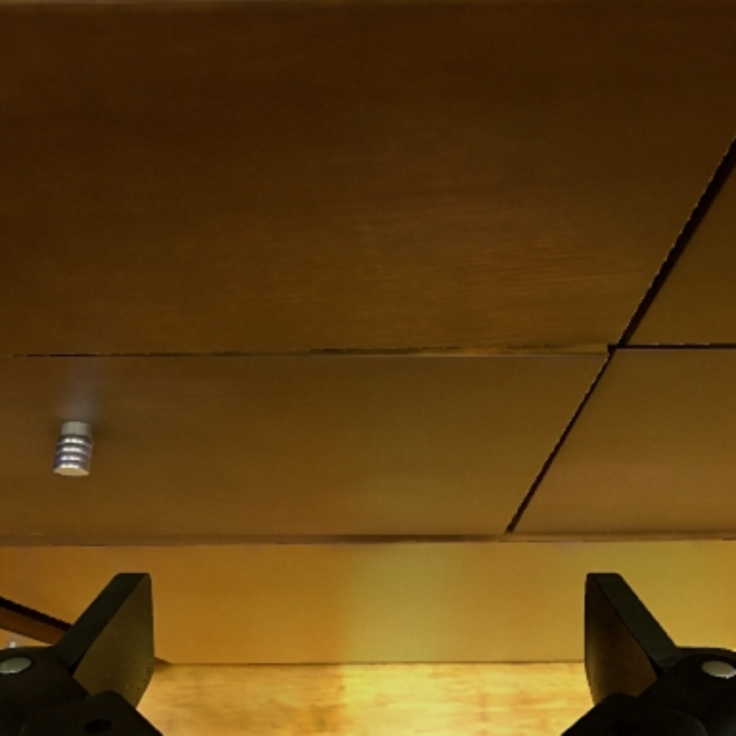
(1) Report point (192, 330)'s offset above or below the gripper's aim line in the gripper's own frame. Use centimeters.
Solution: The gripper's vertical error to point (192, 330), expressed in its own frame, is 5.3 cm up.
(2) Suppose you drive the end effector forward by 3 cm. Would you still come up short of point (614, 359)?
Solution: Yep.
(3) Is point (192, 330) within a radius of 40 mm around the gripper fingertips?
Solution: Nope.
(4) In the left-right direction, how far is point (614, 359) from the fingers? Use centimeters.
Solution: Relative to the jaws, the side-to-side position of point (614, 359) is 7.3 cm to the right.
